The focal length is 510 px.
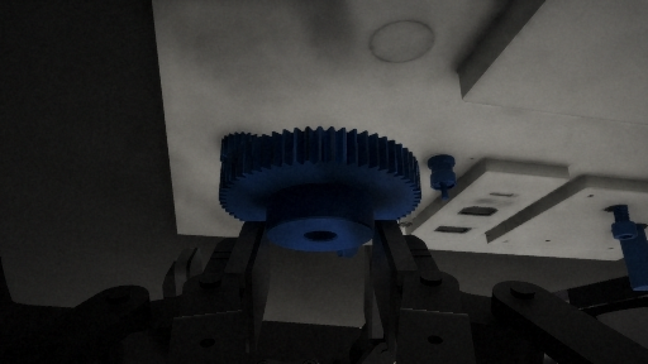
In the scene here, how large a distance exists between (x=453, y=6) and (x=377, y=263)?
0.287 ft

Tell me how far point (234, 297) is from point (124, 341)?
0.023 meters

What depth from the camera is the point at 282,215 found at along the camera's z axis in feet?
0.466

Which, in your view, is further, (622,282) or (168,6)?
(622,282)

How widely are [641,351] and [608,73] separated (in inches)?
4.74

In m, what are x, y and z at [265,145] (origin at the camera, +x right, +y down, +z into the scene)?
(-0.016, -0.010, 0.135)

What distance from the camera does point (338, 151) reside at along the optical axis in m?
0.132

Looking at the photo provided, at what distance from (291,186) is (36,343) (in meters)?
0.073

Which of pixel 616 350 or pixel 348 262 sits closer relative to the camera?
pixel 616 350

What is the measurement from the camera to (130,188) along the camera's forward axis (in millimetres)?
318

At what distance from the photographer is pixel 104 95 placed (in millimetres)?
223

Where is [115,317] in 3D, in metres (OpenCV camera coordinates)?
(-0.041, 0.027, 0.099)

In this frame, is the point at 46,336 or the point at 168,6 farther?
the point at 168,6

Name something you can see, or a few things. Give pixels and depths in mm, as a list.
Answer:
- large blue gear [279,176]: 138 mm
- small blue bolt [622,229]: 300 mm

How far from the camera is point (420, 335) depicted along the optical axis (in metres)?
0.084

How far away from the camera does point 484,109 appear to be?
22.3 cm

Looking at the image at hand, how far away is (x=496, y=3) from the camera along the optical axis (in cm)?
16.4

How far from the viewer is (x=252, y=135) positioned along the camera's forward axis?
24.3 cm
